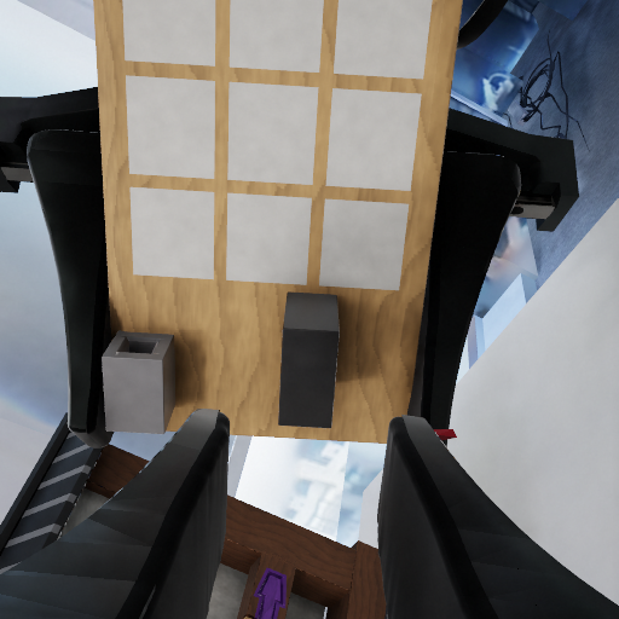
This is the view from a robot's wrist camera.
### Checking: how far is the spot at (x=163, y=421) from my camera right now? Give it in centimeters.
16.9

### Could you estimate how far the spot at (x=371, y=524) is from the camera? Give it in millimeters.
848

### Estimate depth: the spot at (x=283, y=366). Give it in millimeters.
154

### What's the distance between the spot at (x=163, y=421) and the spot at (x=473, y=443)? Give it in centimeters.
57.2

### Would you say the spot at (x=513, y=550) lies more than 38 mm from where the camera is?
yes

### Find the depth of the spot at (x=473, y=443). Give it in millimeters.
697

